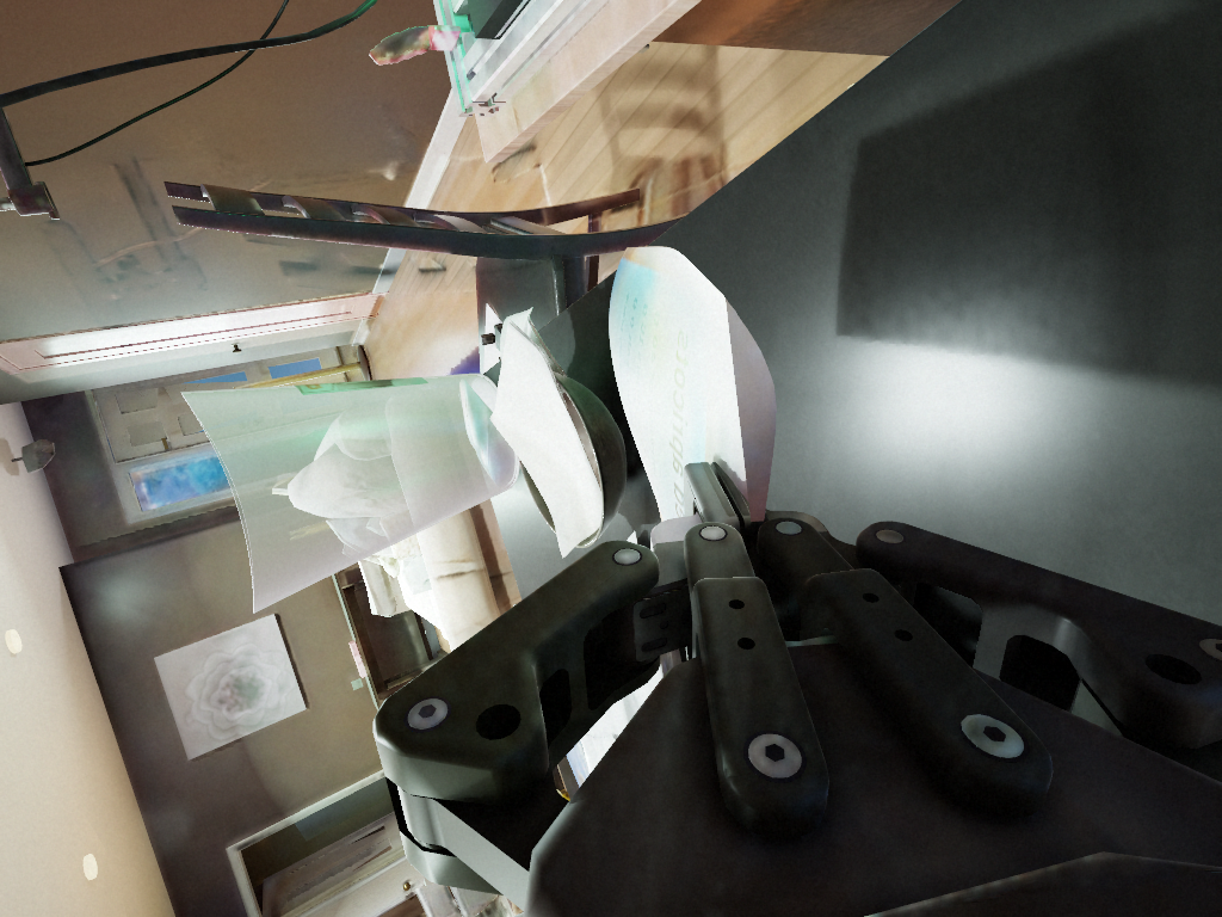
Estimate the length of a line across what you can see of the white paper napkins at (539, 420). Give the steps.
Actual size: about 19.9 cm
Edges: (500, 340), (595, 531)
Size in pixels = sqrt((595 - 500)^2 + (531 - 340)^2) = 213 px
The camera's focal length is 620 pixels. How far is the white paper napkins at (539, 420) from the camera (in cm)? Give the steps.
Distance = focal length * actual size / size in pixels = 620 * 19.9 / 213 = 57.9 cm
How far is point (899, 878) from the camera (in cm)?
6.3
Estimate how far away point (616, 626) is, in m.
0.12
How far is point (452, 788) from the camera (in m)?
0.08
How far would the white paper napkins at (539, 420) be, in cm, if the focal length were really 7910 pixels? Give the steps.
Distance = focal length * actual size / size in pixels = 7910 * 19.9 / 213 = 739.0 cm
